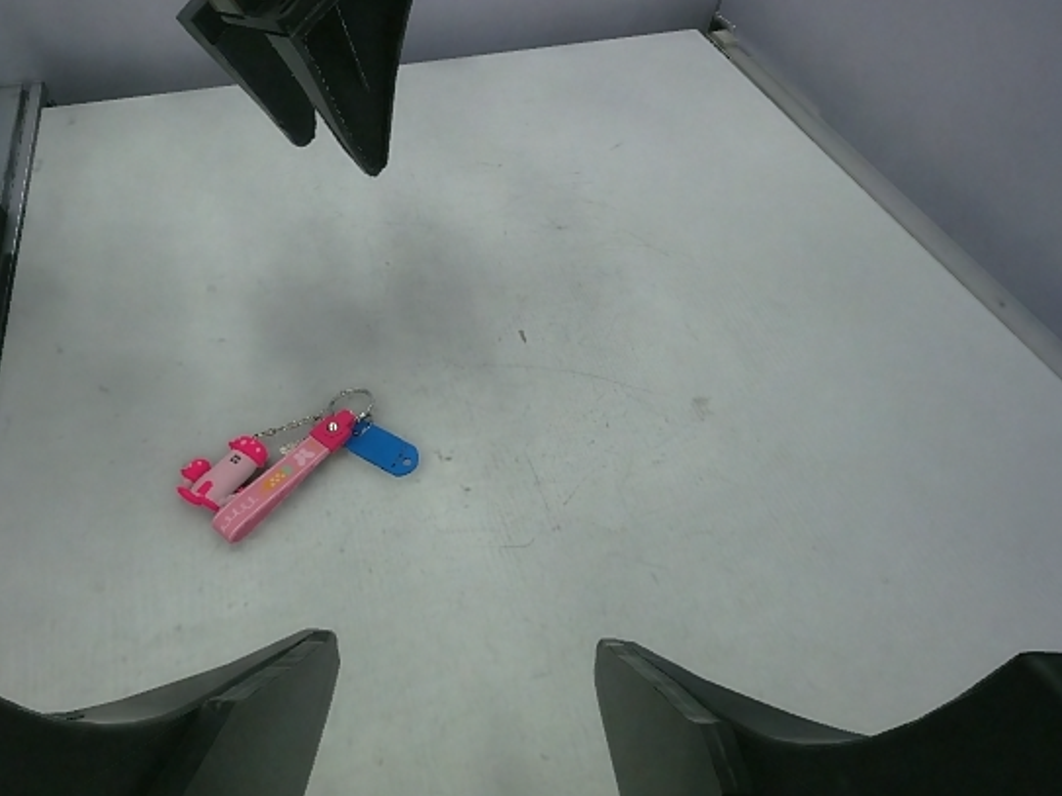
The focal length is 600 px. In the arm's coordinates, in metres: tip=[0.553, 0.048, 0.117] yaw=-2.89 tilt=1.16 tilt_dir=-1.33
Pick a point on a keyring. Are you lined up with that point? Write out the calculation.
Keyring: pixel (272, 489)
Spot straight below the gripper: (458, 721)
Gap right in the image ≈ -0.110 m
Gap up in the image ≈ 0.114 m
Image right, in the arm's axes = (cos(yaw), sin(yaw)) = (cos(-2.89), sin(-2.89)) = (-0.969, -0.249)
Image up, in the arm's axes = (-sin(yaw), cos(yaw)) = (0.249, -0.969)
Move = gap right * image right + gap up * image up = -0.110 * (-0.969, -0.249) + 0.114 * (0.249, -0.969) = (0.135, -0.083) m
Target = tip + move = (0.553, 0.048) + (0.135, -0.083) = (0.688, -0.035) m
Length of the move = sqrt(0.135^2 + (-0.083)^2) = 0.158 m
Lined up (within 0.02 m)? 0.158 >= 0.02, so no
